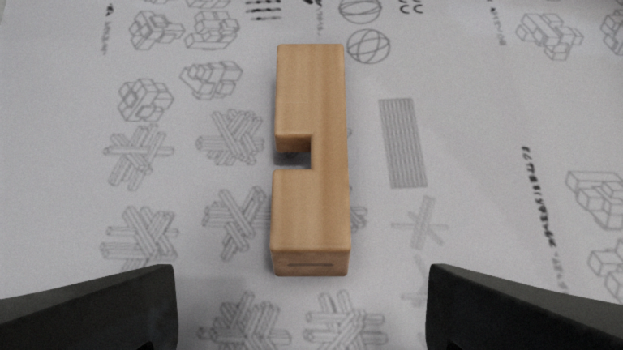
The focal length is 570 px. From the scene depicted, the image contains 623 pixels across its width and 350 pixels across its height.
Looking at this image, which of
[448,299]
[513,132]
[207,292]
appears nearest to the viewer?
[448,299]

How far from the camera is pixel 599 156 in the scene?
0.533 feet

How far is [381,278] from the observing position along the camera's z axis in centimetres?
14.5

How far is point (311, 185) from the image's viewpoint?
0.451ft

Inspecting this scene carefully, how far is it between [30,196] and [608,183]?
0.521 feet

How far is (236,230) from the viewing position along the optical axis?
0.498 ft

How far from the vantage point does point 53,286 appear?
0.145 m

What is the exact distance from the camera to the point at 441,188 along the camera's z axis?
0.517 feet

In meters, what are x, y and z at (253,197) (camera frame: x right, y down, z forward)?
(-0.016, 0.006, 0.157)

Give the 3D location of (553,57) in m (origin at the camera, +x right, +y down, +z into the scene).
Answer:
(0.076, -0.037, 0.180)

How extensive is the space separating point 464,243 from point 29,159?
12.3cm

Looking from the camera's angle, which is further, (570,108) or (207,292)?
(570,108)

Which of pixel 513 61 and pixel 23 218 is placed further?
pixel 513 61

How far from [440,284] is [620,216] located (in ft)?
0.297

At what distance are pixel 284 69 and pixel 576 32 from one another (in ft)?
0.325

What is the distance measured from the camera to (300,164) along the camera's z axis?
0.162 meters

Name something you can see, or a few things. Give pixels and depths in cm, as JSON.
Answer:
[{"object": "light wooden burr stick", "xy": [301, 202], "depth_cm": 13.5}]

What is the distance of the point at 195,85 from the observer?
0.176 metres
